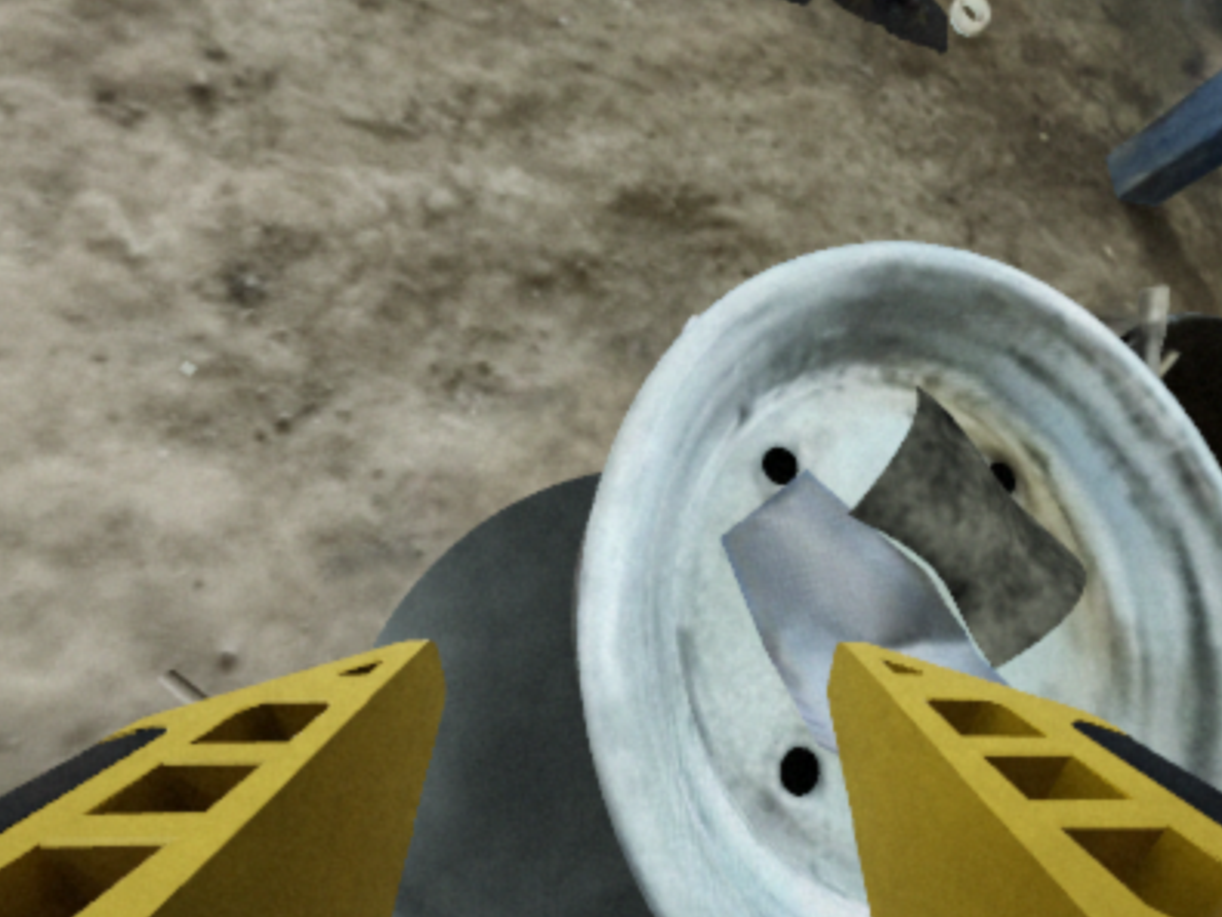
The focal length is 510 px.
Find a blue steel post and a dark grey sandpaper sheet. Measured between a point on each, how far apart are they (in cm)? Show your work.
Blue steel post: pixel (1146, 171), depth ≈ 68.7 cm
Dark grey sandpaper sheet: pixel (1026, 591), depth ≈ 15.0 cm
Gap across the image ≈ 70.8 cm
Depth gap = 68.7 - 15.0 = 53.7 cm
Straight-line distance = sqrt(gap across the image^2 + depth gap^2) = sqrt(70.8^2 + 53.7^2) = 88.9 cm
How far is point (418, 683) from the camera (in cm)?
8.2
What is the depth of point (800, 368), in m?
0.147
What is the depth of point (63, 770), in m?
0.052
